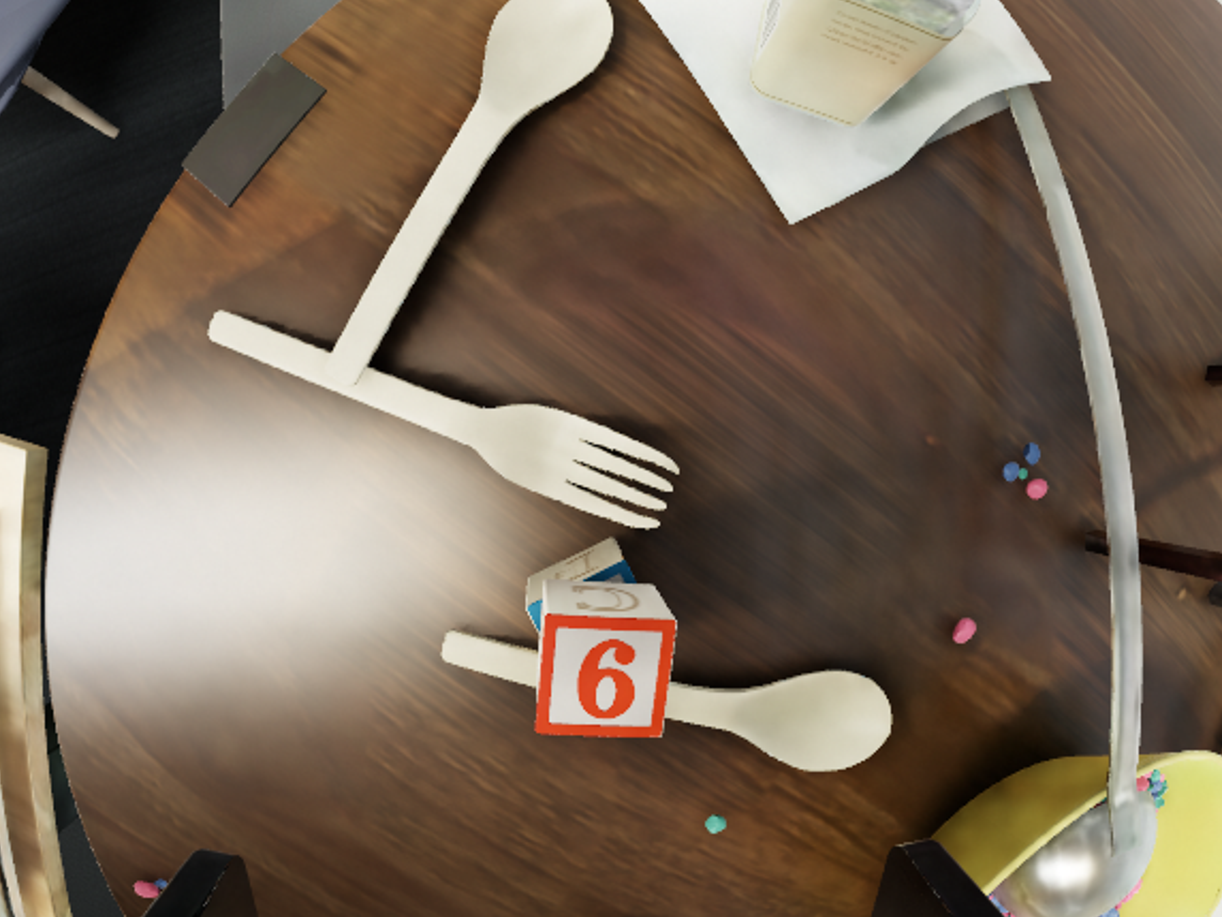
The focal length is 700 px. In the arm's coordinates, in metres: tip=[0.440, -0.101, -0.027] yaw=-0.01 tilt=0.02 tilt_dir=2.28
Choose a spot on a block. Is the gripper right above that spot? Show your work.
Block: at (580, 672)
Where the gripper would land: (564, 710)
Gap right in the image ≈ 0.004 m
Gap up in the image ≈ 0.009 m
Image right, in the arm's axes = (cos(yaw), sin(yaw)) = (cos(-0.01), sin(-0.01)) = (1.000, -0.010)
Image up, in the arm's axes = (-sin(yaw), cos(yaw)) = (0.010, 1.000)
Move = gap right × image right + gap up × image up = 0.004 × (1.000, -0.010) + 0.009 × (0.010, 1.000) = (0.004, 0.009) m
Target = tip + move = (0.440, -0.101) + (0.004, 0.009) = (0.444, -0.092) m
Length of the move = √(0.004² + 0.009²) = 0.010 m
Lined up (within 0.02 m)? 0.010 < 0.02, so yes
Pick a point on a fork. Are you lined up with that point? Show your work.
Fork: at (533, 445)
Where the gripper would land: (564, 710)
Gap right in the image ≈ -0.009 m
Gap up in the image ≈ 0.056 m
Image right, in the arm's axes = (cos(yaw), sin(yaw)) = (cos(-0.01), sin(-0.01)) = (1.000, -0.010)
Image up, in the arm's axes = (-sin(yaw), cos(yaw)) = (0.010, 1.000)
Move = gap right × image right + gap up × image up = -0.009 × (1.000, -0.010) + 0.056 × (0.010, 1.000) = (-0.008, 0.056) m
Target = tip + move = (0.440, -0.101) + (-0.008, 0.056) = (0.432, -0.045) m
Length of the move = √((-0.008)² + 0.056²) = 0.057 m
Lined up (within 0.02 m)? 0.057 ≥ 0.02, so no
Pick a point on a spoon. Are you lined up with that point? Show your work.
Spoon: at (840, 734)
Where the gripper would land: (564, 710)
Gap right in the image ≈ 0.092 m
Gap up in the image ≈ -0.043 m
Image right, in the arm's axes = (cos(yaw), sin(yaw)) = (cos(-0.01), sin(-0.01)) = (1.000, -0.010)
Image up, in the arm's axes = (-sin(yaw), cos(yaw)) = (0.010, 1.000)
Move = gap right × image right + gap up × image up = 0.092 × (1.000, -0.010) + (-0.043) × (0.010, 1.000) = (0.092, -0.044) m
Target = tip + move = (0.440, -0.101) + (0.092, -0.044) = (0.532, -0.145) m
Length of the move = √(0.092² + (-0.044)²) = 0.102 m
Lined up (within 0.02 m)? 0.102 ≥ 0.02, so no
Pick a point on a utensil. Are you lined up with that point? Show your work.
Utensil: at (537, 20)
Where the gripper would land: (564, 710)
Gap right in the image ≈ -0.007 m
Gap up in the image ≈ 0.191 m
Image right, in the arm's axes = (cos(yaw), sin(yaw)) = (cos(-0.01), sin(-0.01)) = (1.000, -0.010)
Image up, in the arm's axes = (-sin(yaw), cos(yaw)) = (0.010, 1.000)
Move = gap right × image right + gap up × image up = -0.007 × (1.000, -0.010) + 0.191 × (0.010, 1.000) = (-0.005, 0.191) m
Target = tip + move = (0.440, -0.101) + (-0.005, 0.191) = (0.435, 0.090) m
Length of the move = √((-0.005)² + 0.191²) = 0.191 m
Lined up (within 0.02 m)? 0.191 ≥ 0.02, so no
